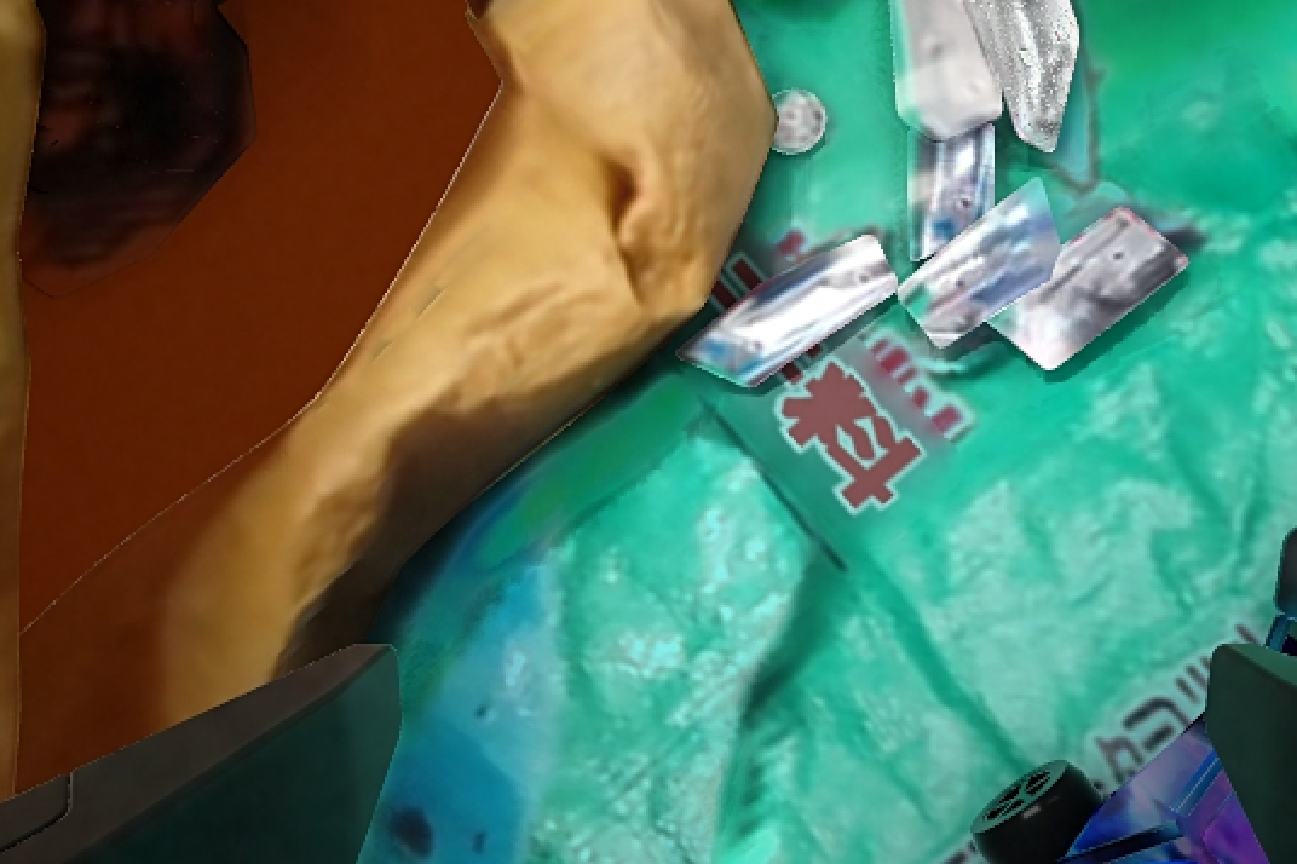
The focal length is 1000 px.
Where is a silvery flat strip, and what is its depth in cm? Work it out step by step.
Pixel: (773, 308)
Opposite edges: (705, 369), (881, 251)
Size in pixels = √((881 - 705)² + (369 - 251)²) = 212 px
Physical size ≈ 5.6 cm
Depth = focal length · physical size / size in pixels = 1000 · 5.6 / 212 = 26.4 cm
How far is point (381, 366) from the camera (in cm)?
21.9
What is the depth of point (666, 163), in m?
0.223
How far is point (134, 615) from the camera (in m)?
0.217
